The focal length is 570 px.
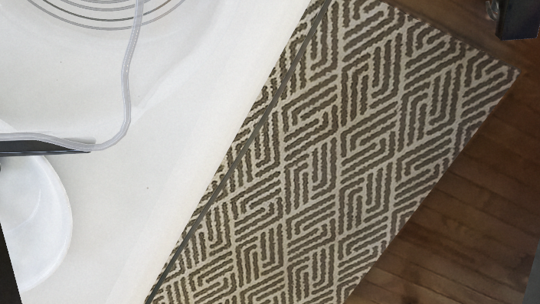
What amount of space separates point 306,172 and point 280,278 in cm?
34.8

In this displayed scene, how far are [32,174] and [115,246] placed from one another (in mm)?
70

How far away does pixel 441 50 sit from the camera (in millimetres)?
1238

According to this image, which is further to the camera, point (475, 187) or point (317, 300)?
point (317, 300)

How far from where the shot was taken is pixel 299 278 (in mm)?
1565

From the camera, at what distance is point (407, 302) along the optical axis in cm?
161.7

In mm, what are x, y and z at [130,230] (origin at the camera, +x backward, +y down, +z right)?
(-356, 49, -87)

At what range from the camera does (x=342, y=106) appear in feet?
4.284

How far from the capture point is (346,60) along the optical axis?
1.250 m

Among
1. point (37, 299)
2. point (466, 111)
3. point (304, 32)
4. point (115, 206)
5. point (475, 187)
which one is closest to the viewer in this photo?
point (115, 206)

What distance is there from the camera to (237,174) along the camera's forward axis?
4.583 feet

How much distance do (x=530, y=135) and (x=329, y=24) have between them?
560 mm

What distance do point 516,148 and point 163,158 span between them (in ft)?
4.021

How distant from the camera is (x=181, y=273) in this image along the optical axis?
155.8cm

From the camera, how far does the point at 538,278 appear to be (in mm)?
91

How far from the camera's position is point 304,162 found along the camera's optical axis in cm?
138.0

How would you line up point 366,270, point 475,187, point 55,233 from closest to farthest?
point 55,233 → point 475,187 → point 366,270

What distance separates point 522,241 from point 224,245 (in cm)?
78.8

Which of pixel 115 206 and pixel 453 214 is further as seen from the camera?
pixel 453 214

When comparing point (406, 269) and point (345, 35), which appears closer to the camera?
point (345, 35)

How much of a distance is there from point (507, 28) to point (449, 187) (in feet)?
1.582

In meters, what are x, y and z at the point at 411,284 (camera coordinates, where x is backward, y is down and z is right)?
(-1.583, 0.369, 0.394)

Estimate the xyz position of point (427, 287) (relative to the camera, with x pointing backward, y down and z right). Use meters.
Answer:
(-1.588, 0.379, 0.441)
